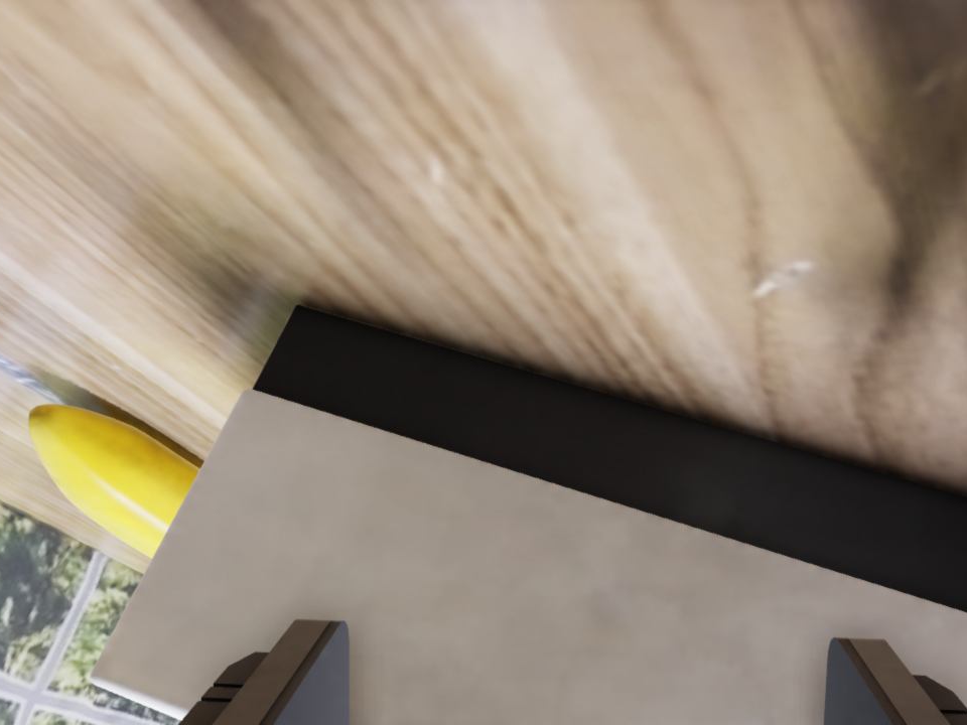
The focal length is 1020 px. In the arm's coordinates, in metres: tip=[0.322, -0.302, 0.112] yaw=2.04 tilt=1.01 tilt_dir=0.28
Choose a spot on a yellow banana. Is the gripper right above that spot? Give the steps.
Yellow banana: pixel (133, 502)
Where the gripper would land: (693, 342)
Offset right in the picture ≈ -0.164 m
Offset up in the picture ≈ -0.160 m
Picture right, in the arm's axes = (cos(yaw), sin(yaw)) = (cos(2.04), sin(2.04)) = (-0.452, 0.892)
Picture up, in the arm's axes = (-sin(yaw), cos(yaw)) = (-0.892, -0.452)
Move = offset right · picture right + offset up · picture up = -0.164 · (-0.452, 0.892) + (-0.160) · (-0.892, -0.452) = (0.217, -0.074) m
New position = tip + move = (0.322, -0.302) + (0.217, -0.074) = (0.539, -0.376) m
Length of the move = √(0.217² + (-0.074)²) = 0.229 m
Lined up (within 0.02 m)? 0.229 ≥ 0.02, so no
